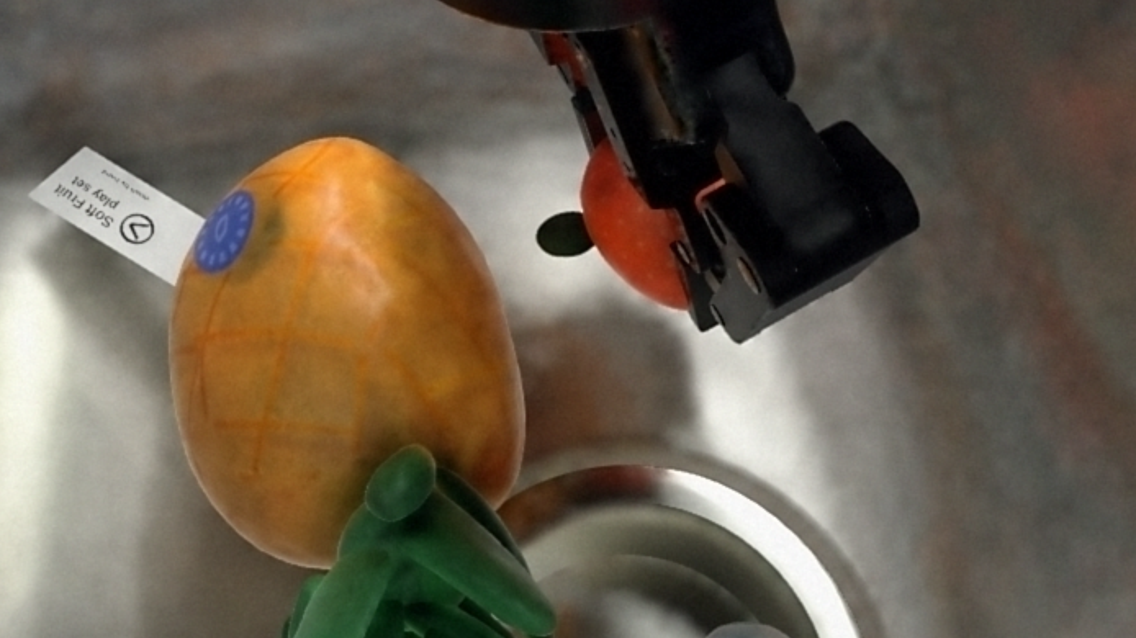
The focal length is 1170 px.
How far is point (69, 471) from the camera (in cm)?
30.3
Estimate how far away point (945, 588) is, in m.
0.28
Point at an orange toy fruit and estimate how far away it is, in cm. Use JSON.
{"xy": [390, 488], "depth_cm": 20.4}
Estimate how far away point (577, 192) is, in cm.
35.2
